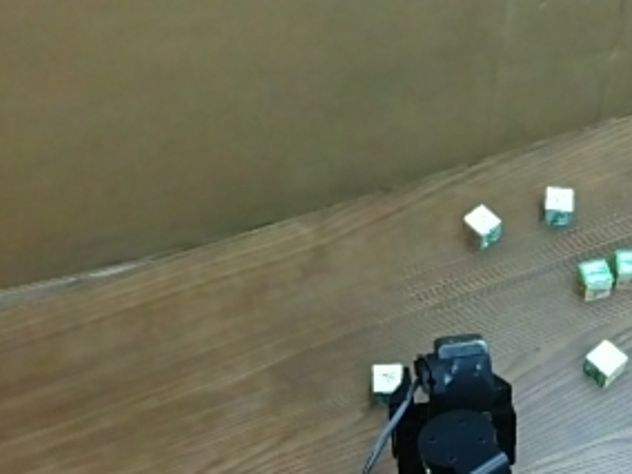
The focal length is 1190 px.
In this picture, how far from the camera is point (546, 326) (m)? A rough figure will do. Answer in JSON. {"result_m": 1.2}
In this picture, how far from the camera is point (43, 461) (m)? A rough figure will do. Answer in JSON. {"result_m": 1.2}
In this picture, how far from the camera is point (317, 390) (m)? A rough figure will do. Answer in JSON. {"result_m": 1.2}
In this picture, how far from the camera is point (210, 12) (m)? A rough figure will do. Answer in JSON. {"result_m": 1.1}
